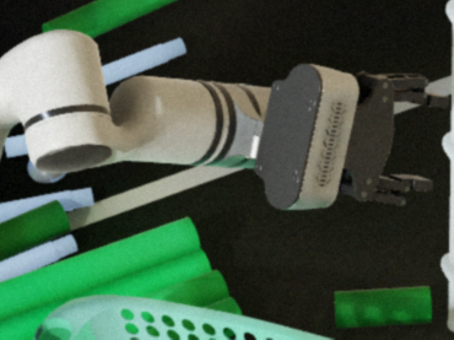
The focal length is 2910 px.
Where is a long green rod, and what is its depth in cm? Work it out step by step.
Pixel: (165, 248)
Opposite edges: (76, 256), (88, 290)
Span in the image = √((88 - 76)² + (290 - 256)²) = 36 px
Actual span ≈ 3.0 cm
Distance from the camera = focal length · actual span / span in the image = 2910 · 3.0 / 36 = 242.5 cm
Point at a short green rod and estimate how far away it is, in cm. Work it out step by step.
Pixel: (376, 307)
Opposite edges: (335, 310), (431, 304)
Span in the image = √((431 - 335)² + (310 - 304)²) = 96 px
Actual span ≈ 8.0 cm
Distance from the camera = focal length · actual span / span in the image = 2910 · 8.0 / 96 = 242.5 cm
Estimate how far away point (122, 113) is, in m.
1.927
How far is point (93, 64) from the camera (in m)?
1.892
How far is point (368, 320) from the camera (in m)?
2.400
